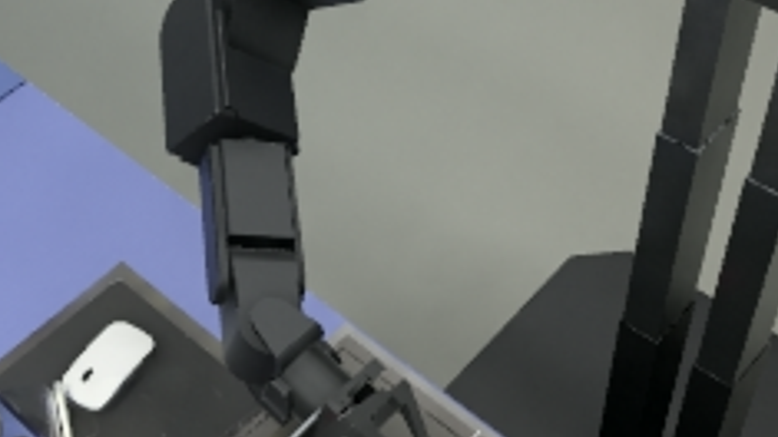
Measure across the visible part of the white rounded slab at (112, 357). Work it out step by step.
Real size ≈ 10.0 cm
Edges: (76, 399), (138, 329)
Size in the image = sqrt((138 - 76)^2 + (399 - 329)^2) = 94 px
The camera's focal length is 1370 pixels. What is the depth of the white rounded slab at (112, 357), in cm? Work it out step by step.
Distance from the camera = focal length * real size / size in the image = 1370 * 10.0 / 94 = 145.7 cm
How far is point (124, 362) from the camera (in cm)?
141.8
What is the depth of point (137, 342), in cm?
143.4
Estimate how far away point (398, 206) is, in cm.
248.1
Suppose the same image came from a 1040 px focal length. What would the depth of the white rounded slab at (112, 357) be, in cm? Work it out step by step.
Distance from the camera = focal length * real size / size in the image = 1040 * 10.0 / 94 = 110.6 cm
